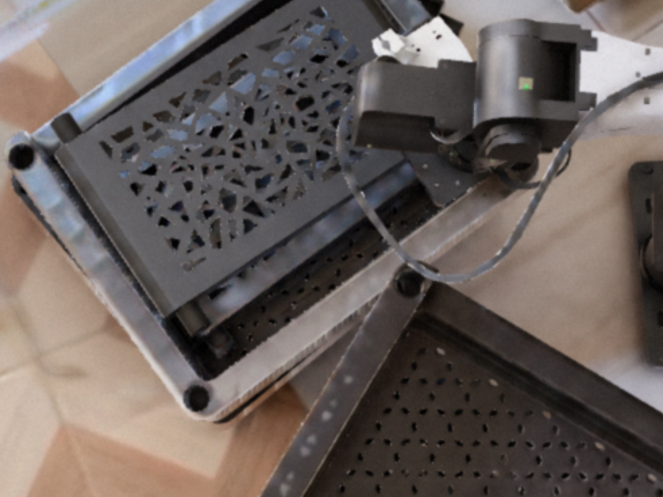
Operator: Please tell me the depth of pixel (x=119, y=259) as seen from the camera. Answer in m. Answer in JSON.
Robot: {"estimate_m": 1.3}
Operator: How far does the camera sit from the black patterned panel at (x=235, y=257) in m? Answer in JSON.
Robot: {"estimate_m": 1.2}
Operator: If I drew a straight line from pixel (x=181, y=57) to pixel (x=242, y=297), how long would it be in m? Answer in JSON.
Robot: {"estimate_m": 0.2}
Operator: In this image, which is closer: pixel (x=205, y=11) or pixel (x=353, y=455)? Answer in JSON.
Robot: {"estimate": "pixel (x=353, y=455)"}
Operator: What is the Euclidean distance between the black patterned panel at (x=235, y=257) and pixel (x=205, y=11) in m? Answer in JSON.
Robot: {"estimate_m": 0.2}
